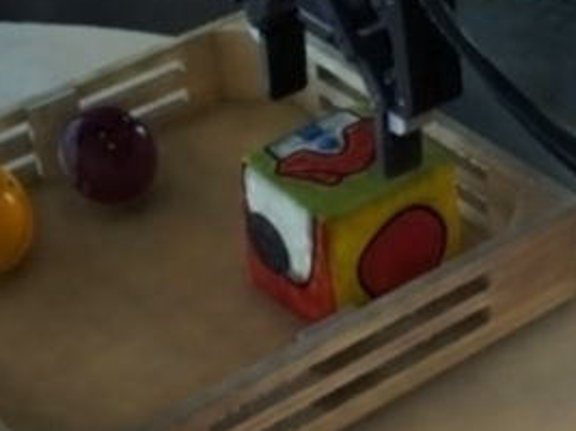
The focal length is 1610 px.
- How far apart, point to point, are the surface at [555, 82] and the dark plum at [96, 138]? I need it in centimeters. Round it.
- approx 43 cm
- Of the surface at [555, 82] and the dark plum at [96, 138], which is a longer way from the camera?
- The surface at [555, 82] is further away.
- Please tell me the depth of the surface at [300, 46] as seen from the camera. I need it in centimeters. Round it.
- About 78 cm from the camera.
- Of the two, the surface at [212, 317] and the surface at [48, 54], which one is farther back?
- It's the surface at [48, 54].
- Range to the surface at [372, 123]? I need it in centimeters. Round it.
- The surface at [372, 123] sits about 79 cm away.
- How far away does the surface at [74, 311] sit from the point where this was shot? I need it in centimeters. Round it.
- Around 82 cm.
